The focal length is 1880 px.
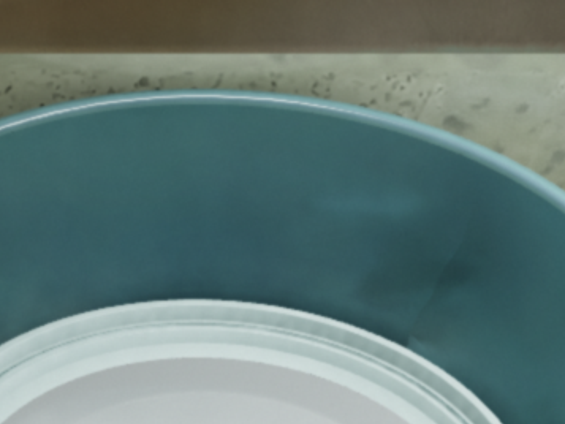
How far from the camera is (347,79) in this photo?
0.750 metres

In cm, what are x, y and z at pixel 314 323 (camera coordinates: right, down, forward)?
(1.2, 4.4, 74.4)

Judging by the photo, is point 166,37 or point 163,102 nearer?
point 166,37

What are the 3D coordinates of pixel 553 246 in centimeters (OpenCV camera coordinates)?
(9.9, 1.2, 69.6)

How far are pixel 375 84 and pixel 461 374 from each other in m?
0.120

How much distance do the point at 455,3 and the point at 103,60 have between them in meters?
0.354

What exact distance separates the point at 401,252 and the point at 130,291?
10.9 centimetres

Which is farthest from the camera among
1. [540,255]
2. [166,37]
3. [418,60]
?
[418,60]

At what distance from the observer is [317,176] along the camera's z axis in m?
0.747

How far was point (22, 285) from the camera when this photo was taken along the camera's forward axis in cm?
72.8

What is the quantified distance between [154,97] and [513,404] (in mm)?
181

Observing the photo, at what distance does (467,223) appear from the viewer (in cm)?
72.5

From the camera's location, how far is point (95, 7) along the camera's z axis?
38.5cm

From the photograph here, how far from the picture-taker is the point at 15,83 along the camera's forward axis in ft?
2.405

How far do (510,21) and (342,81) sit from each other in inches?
13.88

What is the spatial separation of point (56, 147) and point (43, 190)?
0.018 m

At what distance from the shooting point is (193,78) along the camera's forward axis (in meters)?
0.741

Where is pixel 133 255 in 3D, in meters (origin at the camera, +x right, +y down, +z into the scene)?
(-0.059, 0.017, 0.750)

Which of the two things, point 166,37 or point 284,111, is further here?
point 284,111

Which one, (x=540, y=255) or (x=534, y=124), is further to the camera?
(x=534, y=124)

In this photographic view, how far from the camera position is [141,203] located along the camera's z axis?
74.7 centimetres

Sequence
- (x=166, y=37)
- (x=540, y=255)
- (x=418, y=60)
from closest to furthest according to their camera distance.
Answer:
(x=166, y=37), (x=540, y=255), (x=418, y=60)

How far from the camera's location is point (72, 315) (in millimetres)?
739
